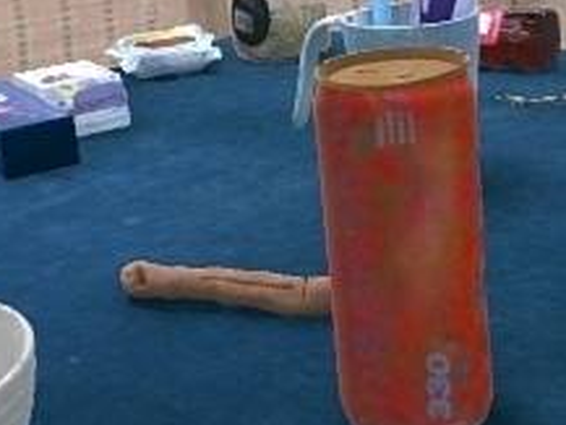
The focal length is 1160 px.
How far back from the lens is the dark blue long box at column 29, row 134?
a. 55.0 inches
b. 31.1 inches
b
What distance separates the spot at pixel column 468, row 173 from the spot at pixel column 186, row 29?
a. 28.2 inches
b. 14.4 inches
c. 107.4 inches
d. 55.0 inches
a
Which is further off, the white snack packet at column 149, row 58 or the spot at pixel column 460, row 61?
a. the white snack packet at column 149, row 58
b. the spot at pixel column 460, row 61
a
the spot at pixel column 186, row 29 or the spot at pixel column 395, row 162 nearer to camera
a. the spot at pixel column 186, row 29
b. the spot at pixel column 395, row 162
b
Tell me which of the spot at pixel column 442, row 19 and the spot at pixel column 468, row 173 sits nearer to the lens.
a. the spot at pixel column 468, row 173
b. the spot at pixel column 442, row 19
a
